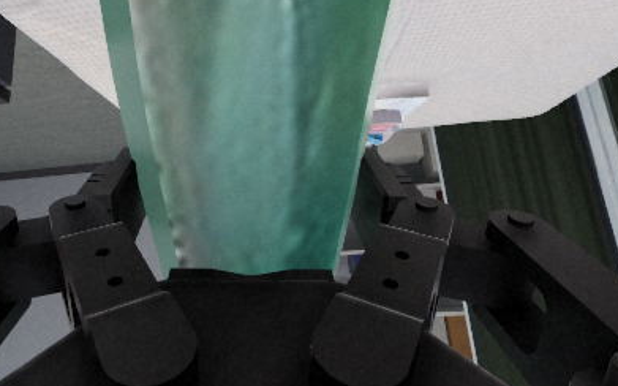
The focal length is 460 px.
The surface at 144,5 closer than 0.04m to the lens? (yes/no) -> no
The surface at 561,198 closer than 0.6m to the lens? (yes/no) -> no
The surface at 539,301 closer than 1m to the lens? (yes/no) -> no
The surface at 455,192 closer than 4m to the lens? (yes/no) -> yes
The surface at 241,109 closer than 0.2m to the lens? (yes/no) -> yes
